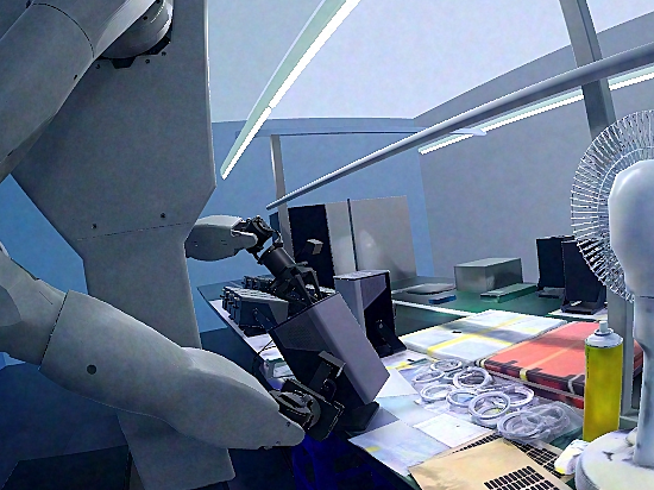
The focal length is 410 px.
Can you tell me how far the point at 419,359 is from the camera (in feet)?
3.783

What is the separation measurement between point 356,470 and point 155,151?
1450 millimetres

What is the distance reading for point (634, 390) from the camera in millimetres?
642

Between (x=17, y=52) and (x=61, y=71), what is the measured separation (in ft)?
0.187

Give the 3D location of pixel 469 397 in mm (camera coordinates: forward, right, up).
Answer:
(816, 305, -336)

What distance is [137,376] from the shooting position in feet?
1.226

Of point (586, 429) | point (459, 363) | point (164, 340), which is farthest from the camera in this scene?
point (459, 363)

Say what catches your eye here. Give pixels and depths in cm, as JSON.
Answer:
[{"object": "blue stool", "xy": [327, 452], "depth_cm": 109.5}, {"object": "yellow spray can", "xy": [604, 370], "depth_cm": 49.5}, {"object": "dark grey box", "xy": [256, 315], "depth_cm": 177.4}, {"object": "white desk fan", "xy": [649, 226], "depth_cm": 33.4}]

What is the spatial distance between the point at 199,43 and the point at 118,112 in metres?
0.167

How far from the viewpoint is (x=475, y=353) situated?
1051mm

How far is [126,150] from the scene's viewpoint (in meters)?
0.544

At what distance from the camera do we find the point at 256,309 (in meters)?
1.775

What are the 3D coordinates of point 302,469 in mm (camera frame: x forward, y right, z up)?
(1407, -112, -851)

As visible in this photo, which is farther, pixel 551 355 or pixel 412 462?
pixel 551 355

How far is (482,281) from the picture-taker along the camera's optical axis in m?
1.980

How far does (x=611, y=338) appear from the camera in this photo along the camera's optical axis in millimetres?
500

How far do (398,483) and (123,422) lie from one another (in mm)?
443

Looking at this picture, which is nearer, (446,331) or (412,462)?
(412,462)
